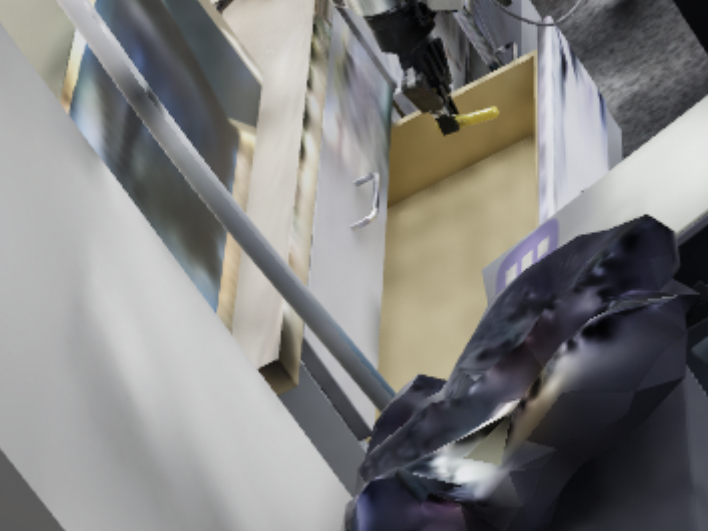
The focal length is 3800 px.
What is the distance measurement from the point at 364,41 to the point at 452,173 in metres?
0.197

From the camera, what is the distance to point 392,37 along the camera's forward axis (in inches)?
173.71

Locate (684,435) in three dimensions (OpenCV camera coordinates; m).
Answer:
(0.306, 0.158, 3.524)

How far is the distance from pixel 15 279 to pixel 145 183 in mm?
569

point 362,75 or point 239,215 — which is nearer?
point 239,215

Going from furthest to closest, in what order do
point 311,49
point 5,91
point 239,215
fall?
point 311,49 > point 239,215 > point 5,91

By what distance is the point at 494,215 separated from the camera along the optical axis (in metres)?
4.538

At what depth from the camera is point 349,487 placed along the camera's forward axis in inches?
159.97

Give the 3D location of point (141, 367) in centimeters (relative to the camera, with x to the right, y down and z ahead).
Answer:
(-19.9, 9.6, 355.7)

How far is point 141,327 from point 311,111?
0.763m

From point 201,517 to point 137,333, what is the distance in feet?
0.639

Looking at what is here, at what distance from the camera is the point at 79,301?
11.459 feet

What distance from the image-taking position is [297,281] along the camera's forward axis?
3885mm

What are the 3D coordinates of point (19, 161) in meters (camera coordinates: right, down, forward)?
(-0.311, -0.097, 3.520)

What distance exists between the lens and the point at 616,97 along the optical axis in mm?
5895

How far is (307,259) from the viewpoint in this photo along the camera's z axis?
4.068 meters

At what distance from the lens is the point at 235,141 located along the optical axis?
166.70 inches

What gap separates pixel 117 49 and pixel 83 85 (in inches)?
6.66

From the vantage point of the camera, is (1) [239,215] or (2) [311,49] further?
(2) [311,49]

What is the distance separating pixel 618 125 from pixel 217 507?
2.357 meters

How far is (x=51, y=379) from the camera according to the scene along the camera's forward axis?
334.6 centimetres

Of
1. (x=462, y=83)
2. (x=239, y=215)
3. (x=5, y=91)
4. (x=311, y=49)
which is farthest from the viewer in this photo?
(x=462, y=83)
